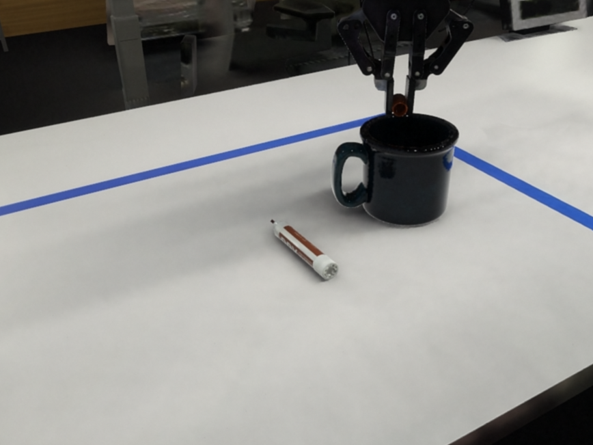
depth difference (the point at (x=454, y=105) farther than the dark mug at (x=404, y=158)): 35 centimetres.
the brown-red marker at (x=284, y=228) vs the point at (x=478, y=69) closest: The brown-red marker at (x=284, y=228).
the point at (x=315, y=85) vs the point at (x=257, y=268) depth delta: 47 centimetres.
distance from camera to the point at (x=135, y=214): 68 centimetres.
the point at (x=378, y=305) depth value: 52 centimetres.
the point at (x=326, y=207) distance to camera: 68 centimetres.
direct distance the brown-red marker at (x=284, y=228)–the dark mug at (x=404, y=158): 14 centimetres.
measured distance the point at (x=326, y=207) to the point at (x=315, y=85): 43 centimetres.
